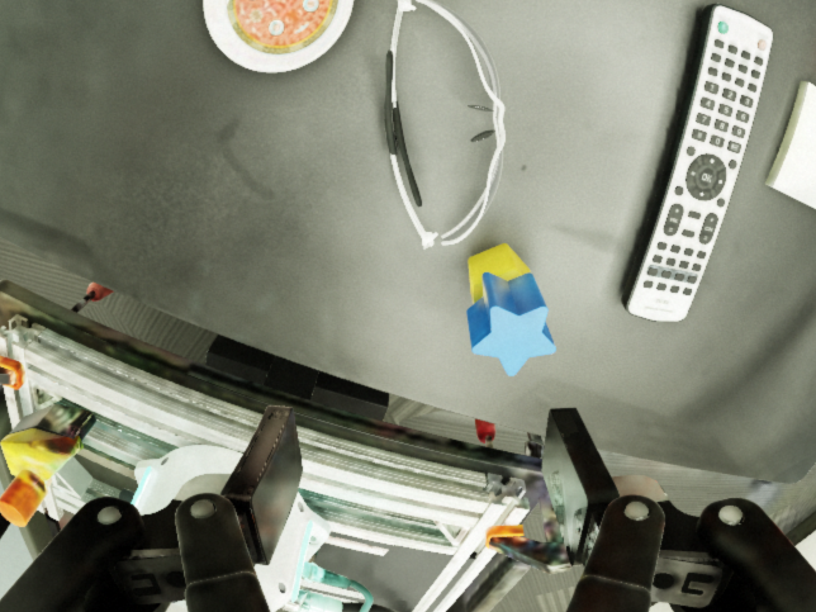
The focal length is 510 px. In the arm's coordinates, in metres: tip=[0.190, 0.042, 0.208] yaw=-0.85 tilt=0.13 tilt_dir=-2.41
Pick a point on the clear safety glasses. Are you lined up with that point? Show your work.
Clear safety glasses: at (488, 193)
Spot straight below the gripper: (425, 216)
Offset right in the image ≈ 0.032 m
Offset up in the image ≈ 0.027 m
Image right, in the arm's axes = (cos(yaw), sin(yaw)) = (cos(-0.85), sin(-0.85)) = (0.660, -0.751)
Image up, in the arm's axes = (-sin(yaw), cos(yaw)) = (0.751, 0.660)
Move = offset right × image right + offset up × image up = 0.032 × (0.660, -0.751) + 0.027 × (0.751, 0.660) = (0.041, -0.006) m
New position = tip + move = (0.190, 0.042) + (0.041, -0.006) = (0.231, 0.036) m
Length of the move = √(0.041² + (-0.006)²) = 0.041 m
Lined up (within 0.02 m)? 0.041 ≥ 0.02, so no
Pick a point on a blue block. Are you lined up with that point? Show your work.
Blue block: at (523, 306)
Spot straight below the gripper: (425, 216)
Offset right in the image ≈ 0.049 m
Offset up in the image ≈ -0.022 m
Image right, in the arm's axes = (cos(yaw), sin(yaw)) = (cos(-0.85), sin(-0.85)) = (0.660, -0.751)
Image up, in the arm's axes = (-sin(yaw), cos(yaw)) = (0.751, 0.660)
Move = offset right × image right + offset up × image up = 0.049 × (0.660, -0.751) + (-0.022) × (0.751, 0.660) = (0.016, -0.051) m
New position = tip + move = (0.190, 0.042) + (0.016, -0.051) = (0.206, -0.009) m
Length of the move = √(0.016² + (-0.051)²) = 0.053 m
Lined up (within 0.02 m)? 0.053 ≥ 0.02, so no
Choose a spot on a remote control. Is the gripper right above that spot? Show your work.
Remote control: at (694, 152)
Spot straight below the gripper: (425, 216)
Offset right in the image ≈ 0.158 m
Offset up in the image ≈ 0.050 m
Image right, in the arm's axes = (cos(yaw), sin(yaw)) = (cos(-0.85), sin(-0.85)) = (0.660, -0.751)
Image up, in the arm's axes = (-sin(yaw), cos(yaw)) = (0.751, 0.660)
Move = offset right × image right + offset up × image up = 0.158 × (0.660, -0.751) + 0.050 × (0.751, 0.660) = (0.142, -0.086) m
New position = tip + move = (0.190, 0.042) + (0.142, -0.086) = (0.332, -0.044) m
Length of the move = √(0.142² + (-0.086)²) = 0.166 m
Lined up (within 0.02 m)? 0.166 ≥ 0.02, so no
